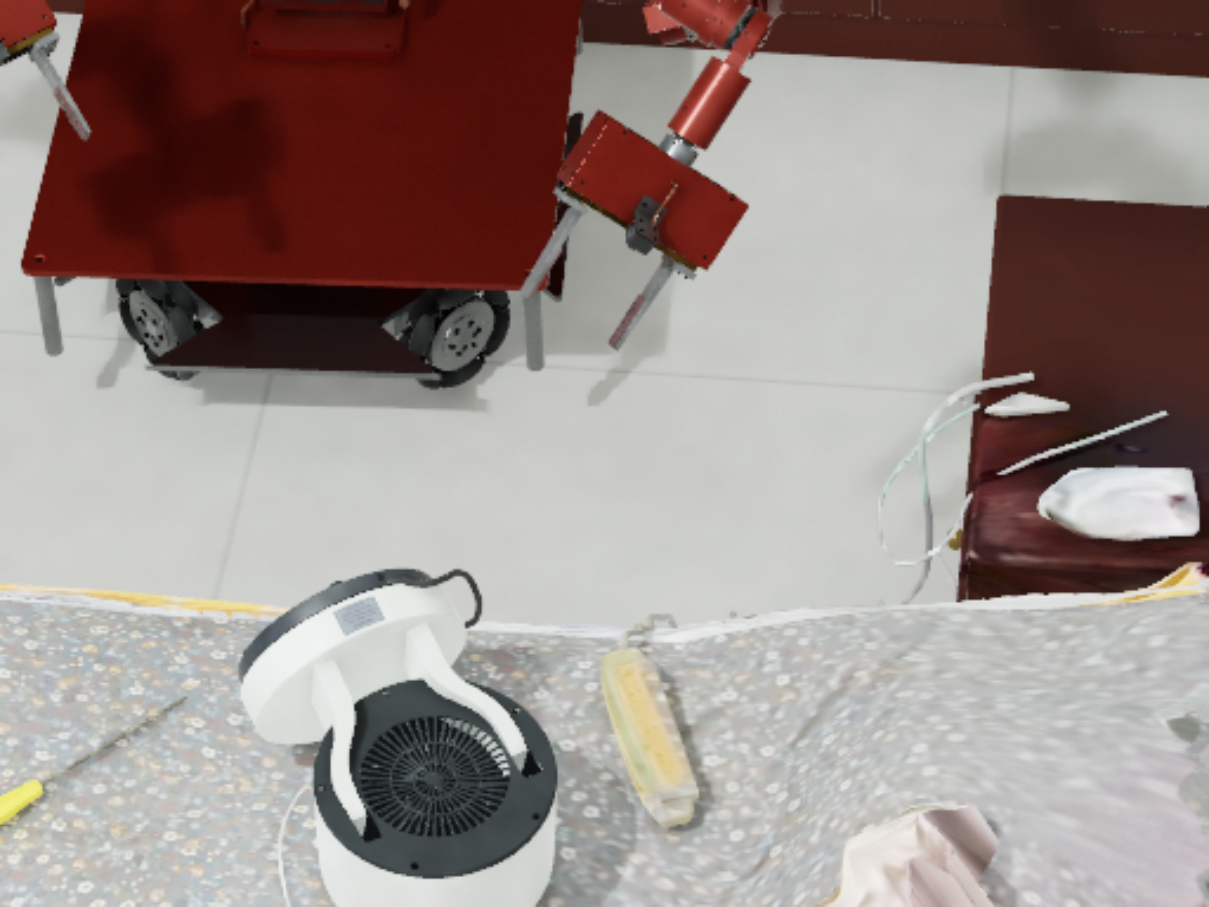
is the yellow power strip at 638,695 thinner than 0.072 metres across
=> Yes.
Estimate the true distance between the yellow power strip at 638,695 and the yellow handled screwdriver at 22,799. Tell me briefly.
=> Somewhere around 0.54 metres.
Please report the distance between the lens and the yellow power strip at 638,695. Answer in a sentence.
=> The yellow power strip at 638,695 sits about 3.76 metres away.
